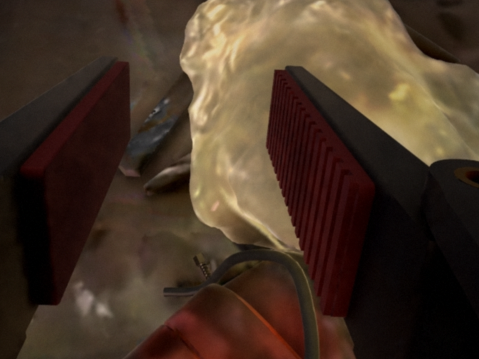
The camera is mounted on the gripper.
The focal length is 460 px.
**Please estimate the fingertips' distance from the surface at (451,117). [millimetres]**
134 millimetres

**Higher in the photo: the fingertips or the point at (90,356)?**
The fingertips

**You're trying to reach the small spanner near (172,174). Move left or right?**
Left

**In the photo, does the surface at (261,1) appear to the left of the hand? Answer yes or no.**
No

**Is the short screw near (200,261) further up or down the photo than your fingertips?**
Down

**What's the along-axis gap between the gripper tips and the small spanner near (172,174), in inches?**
6.0 inches

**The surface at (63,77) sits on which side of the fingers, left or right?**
Left

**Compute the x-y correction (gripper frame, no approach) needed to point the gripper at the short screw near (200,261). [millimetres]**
1 millimetre to the left; 120 millimetres down

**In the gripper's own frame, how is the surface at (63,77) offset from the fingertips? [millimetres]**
107 millimetres left, then 44 millimetres down, then 230 millimetres forward

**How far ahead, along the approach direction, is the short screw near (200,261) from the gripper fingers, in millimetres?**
100 millimetres

